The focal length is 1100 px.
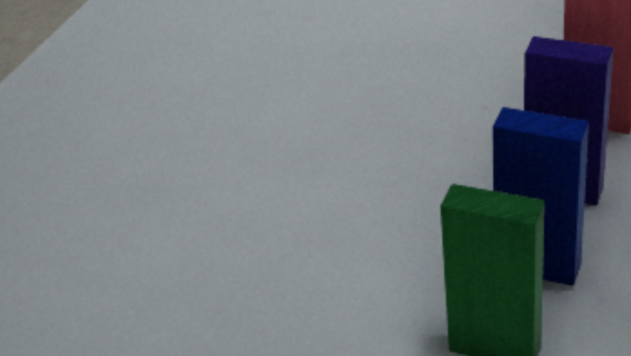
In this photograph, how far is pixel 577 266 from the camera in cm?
24.7

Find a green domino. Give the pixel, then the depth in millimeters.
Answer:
[495,267], 215 millimeters

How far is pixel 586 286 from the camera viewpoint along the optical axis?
248mm

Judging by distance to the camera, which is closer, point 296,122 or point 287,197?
point 287,197

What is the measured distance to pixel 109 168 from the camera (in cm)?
30.3

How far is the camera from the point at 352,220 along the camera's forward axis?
275 millimetres

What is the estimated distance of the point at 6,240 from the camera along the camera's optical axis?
28.5cm

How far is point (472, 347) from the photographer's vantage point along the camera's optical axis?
234 mm

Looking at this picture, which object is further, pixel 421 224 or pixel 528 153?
pixel 421 224

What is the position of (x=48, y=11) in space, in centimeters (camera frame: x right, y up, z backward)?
(-45.0, 28.0, -187.7)

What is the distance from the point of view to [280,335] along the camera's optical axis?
0.248 metres

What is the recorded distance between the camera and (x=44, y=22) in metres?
1.850

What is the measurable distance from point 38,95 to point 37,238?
0.066 metres

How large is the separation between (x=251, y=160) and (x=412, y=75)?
57mm

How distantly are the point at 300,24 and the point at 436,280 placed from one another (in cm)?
12.3

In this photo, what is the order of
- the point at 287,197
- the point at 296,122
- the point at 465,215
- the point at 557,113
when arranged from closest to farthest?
the point at 465,215, the point at 557,113, the point at 287,197, the point at 296,122

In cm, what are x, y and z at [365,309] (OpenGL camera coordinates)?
(1.1, -3.0, -25.1)

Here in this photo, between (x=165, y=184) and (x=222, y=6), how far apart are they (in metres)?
0.090
